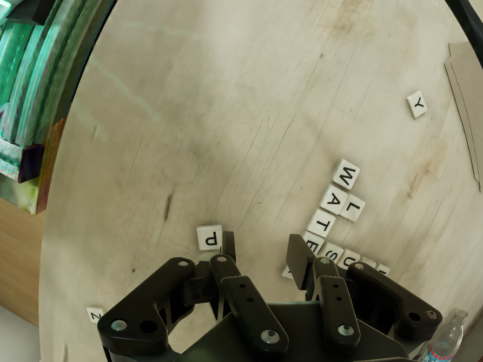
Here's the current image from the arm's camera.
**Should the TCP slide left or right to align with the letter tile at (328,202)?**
right

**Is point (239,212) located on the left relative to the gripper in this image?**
yep

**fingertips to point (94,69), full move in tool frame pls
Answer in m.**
left by 0.12 metres / up by 0.13 metres / forward by 0.03 metres

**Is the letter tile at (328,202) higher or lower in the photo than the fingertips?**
higher

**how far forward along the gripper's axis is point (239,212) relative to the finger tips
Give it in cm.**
roughly 3 centimetres

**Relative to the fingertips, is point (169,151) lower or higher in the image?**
higher

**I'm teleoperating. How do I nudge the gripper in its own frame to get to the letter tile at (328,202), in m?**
right by 0.06 metres / up by 0.02 metres / forward by 0.03 metres

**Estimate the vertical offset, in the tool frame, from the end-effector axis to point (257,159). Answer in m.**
up by 0.05 metres

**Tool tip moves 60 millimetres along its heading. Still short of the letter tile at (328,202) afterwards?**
nope

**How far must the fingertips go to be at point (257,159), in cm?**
roughly 6 centimetres

